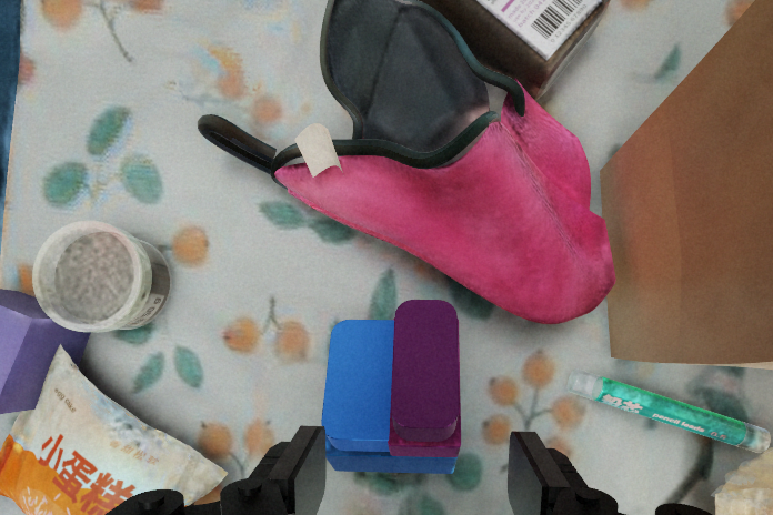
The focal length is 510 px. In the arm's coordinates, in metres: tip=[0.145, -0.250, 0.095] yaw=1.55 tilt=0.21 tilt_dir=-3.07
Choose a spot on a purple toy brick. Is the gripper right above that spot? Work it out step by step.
Purple toy brick: pixel (427, 343)
Where the gripper would land: (418, 431)
Gap right in the image ≈ 0.002 m
Gap up in the image ≈ 0.035 m
Image right, in the arm's axes = (cos(yaw), sin(yaw)) = (cos(1.55), sin(1.55)) = (0.021, 1.000)
Image up, in the arm's axes = (-sin(yaw), cos(yaw)) = (-1.000, 0.021)
Move = gap right * image right + gap up * image up = 0.002 * (0.021, 1.000) + 0.035 * (-1.000, 0.021) = (-0.035, 0.003) m
Target = tip + move = (0.145, -0.250) + (-0.035, 0.003) = (0.110, -0.247) m
Length of the move = sqrt((-0.035)^2 + 0.003^2) = 0.035 m
Lined up (within 0.02 m)? 0.035 >= 0.02, so no
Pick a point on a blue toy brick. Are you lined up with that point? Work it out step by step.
Blue toy brick: pixel (347, 417)
Where the gripper would land: (418, 431)
Gap right in the image ≈ -0.032 m
Gap up in the image ≈ 0.002 m
Image right, in the arm's axes = (cos(yaw), sin(yaw)) = (cos(1.55), sin(1.55)) = (0.021, 1.000)
Image up, in the arm's axes = (-sin(yaw), cos(yaw)) = (-1.000, 0.021)
Move = gap right * image right + gap up * image up = -0.032 * (0.021, 1.000) + 0.002 * (-1.000, 0.021) = (-0.003, -0.032) m
Target = tip + move = (0.145, -0.250) + (-0.003, -0.032) = (0.142, -0.282) m
Length of the move = sqrt((-0.003)^2 + (-0.032)^2) = 0.032 m
Lined up (within 0.02 m)? 0.032 >= 0.02, so no
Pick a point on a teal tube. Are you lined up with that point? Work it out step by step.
Teal tube: pixel (722, 433)
Where the gripper would land: (418, 431)
Gap right in the image ≈ 0.162 m
Gap up in the image ≈ -0.009 m
Image right, in the arm's axes = (cos(yaw), sin(yaw)) = (cos(1.55), sin(1.55)) = (0.021, 1.000)
Image up, in the arm's axes = (-sin(yaw), cos(yaw)) = (-1.000, 0.021)
Move = gap right * image right + gap up * image up = 0.162 * (0.021, 1.000) + (-0.009) * (-1.000, 0.021) = (0.012, 0.162) m
Target = tip + move = (0.145, -0.250) + (0.012, 0.162) = (0.157, -0.088) m
Length of the move = sqrt(0.012^2 + 0.162^2) = 0.162 m
Lined up (within 0.02 m)? 0.162 >= 0.02, so no
